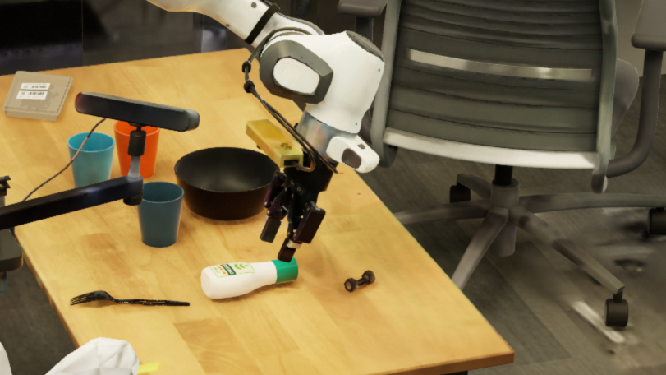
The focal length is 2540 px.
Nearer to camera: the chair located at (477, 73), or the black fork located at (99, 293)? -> the black fork
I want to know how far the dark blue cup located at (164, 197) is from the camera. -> about 4.00 m
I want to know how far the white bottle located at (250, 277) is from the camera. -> about 3.82 m
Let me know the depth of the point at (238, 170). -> about 4.16 m
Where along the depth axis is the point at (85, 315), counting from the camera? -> about 3.77 m
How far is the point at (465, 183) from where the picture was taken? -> about 5.70 m
